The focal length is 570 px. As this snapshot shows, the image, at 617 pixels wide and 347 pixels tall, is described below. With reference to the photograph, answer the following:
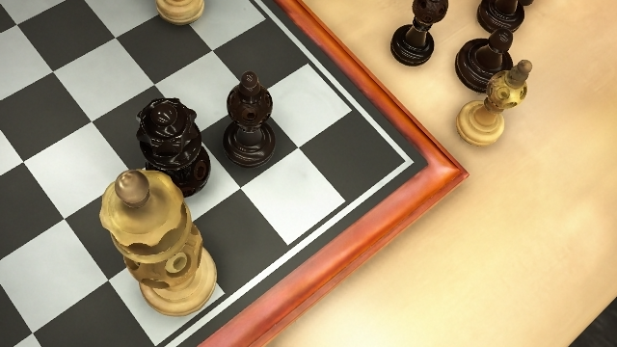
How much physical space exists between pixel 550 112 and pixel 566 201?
2.40 inches

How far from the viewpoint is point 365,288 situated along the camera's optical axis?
1.004ft

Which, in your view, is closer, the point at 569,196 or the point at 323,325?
the point at 323,325

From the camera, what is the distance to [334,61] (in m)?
0.339

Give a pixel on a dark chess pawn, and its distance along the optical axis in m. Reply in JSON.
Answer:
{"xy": [478, 53], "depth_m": 0.357}

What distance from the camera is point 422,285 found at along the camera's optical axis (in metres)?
0.310

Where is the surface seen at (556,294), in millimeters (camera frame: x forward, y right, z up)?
(315, 137, -67)

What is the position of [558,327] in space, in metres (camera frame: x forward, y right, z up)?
(0.308, 0.135, -0.083)

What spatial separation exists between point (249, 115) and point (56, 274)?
0.394ft

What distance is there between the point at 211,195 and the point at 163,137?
6.6cm

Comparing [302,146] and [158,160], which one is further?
[302,146]

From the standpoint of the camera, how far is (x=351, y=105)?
0.328m

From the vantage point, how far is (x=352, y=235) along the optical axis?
0.297 metres

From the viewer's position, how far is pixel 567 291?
317 mm

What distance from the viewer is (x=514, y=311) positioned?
309 mm

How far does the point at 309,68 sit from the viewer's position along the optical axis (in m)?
0.335

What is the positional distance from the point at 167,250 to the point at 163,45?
17.3cm
